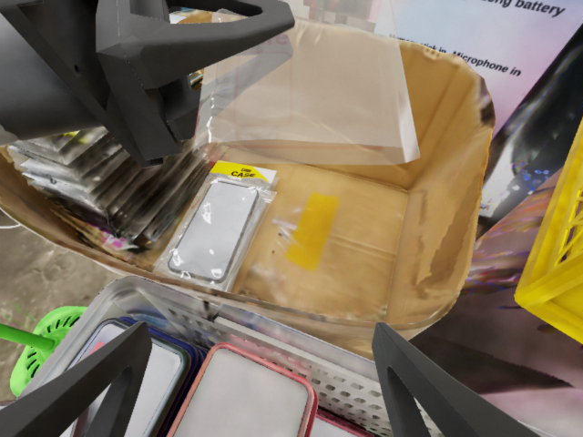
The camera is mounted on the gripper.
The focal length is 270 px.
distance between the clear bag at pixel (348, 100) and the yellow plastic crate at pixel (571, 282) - 12.4 cm
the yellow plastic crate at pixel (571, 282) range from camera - 12.4 cm
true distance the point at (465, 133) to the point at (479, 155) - 7.1 cm
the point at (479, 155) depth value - 29.0 cm
